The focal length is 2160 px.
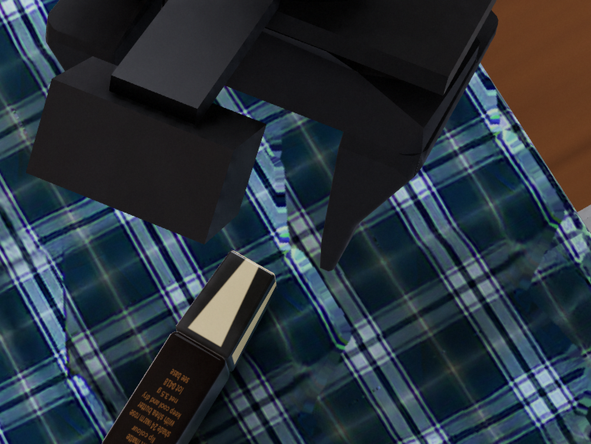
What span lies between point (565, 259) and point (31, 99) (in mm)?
177

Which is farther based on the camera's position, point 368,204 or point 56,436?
point 56,436

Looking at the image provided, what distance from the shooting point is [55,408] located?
659mm

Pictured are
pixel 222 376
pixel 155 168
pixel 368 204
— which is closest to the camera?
pixel 155 168

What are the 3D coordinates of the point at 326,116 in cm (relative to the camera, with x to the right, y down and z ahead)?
(0.7, -2.5, 51.9)

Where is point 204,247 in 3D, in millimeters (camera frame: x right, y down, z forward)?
(-28, 8, 672)

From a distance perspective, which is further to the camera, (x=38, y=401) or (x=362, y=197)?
(x=38, y=401)

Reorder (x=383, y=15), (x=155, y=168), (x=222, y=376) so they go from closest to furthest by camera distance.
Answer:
(x=155, y=168) < (x=383, y=15) < (x=222, y=376)

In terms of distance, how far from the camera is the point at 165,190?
1.492 feet

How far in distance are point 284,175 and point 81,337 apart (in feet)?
0.265

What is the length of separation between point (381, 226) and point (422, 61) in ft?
0.580

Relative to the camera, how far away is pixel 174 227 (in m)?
0.456

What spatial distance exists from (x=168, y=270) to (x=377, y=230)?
0.066 metres

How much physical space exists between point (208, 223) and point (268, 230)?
0.219 m

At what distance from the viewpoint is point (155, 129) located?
45.2cm

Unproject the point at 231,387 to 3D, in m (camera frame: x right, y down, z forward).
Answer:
(-0.020, 0.050, 0.658)

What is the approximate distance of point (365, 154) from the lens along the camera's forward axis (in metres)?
0.521

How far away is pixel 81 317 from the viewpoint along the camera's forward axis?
2.191 ft

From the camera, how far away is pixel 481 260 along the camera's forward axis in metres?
0.667

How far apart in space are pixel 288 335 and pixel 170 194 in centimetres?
21.3

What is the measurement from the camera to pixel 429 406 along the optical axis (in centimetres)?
65.3

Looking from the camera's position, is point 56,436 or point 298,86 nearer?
point 298,86

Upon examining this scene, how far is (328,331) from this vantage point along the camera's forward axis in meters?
0.662
